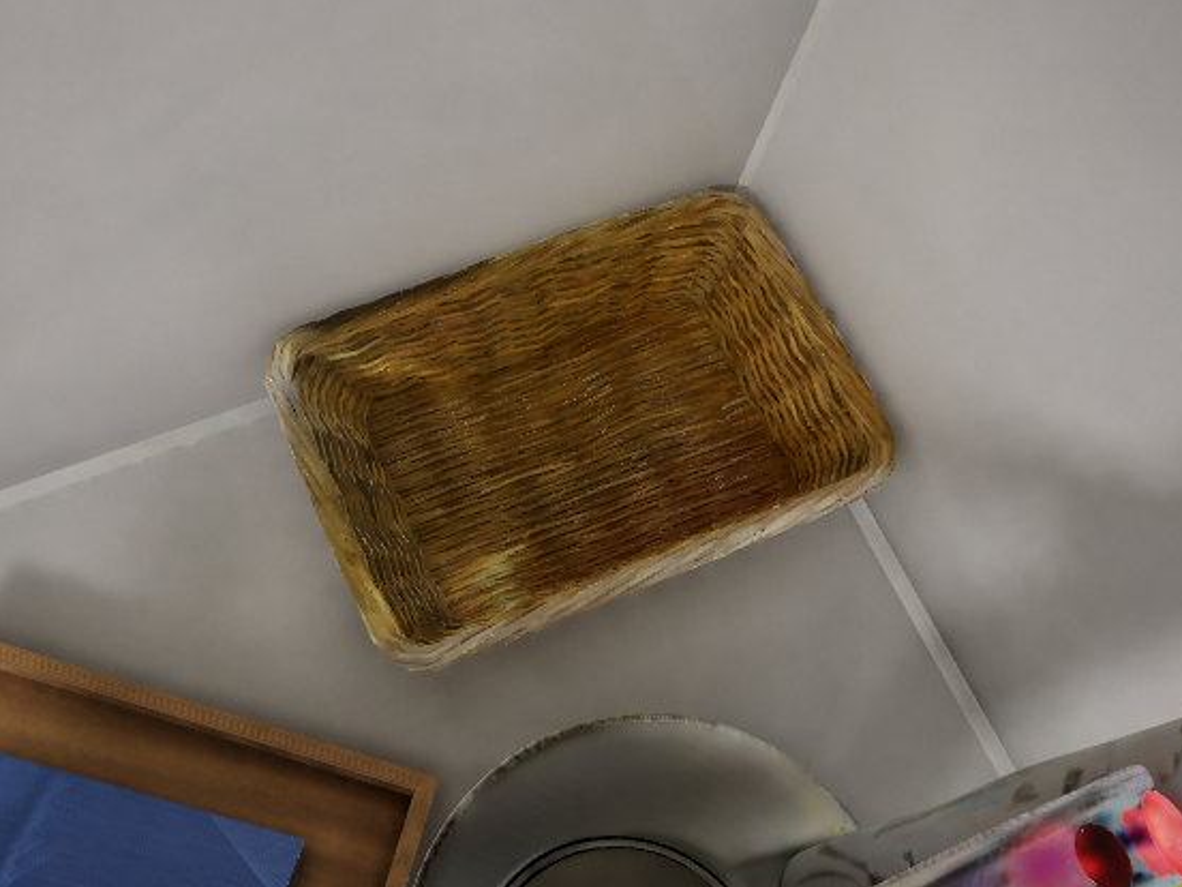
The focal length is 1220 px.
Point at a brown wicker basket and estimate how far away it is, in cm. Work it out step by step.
Pixel: (690, 361)
Edges: (319, 519), (824, 315)
Size in pixels = √((824 - 319)² + (519 - 315)²) = 545 px
Real size ≈ 24.8 cm
Depth = focal length × real size / size in pixels = 1220 × 24.8 / 545 = 55.5 cm
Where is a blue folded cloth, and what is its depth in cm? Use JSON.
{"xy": [7, 870], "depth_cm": 47.8}
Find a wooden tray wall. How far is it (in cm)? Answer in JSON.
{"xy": [35, 665], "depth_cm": 50.6}
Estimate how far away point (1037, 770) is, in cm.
34.4
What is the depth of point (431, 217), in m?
0.50
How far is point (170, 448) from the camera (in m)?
0.57
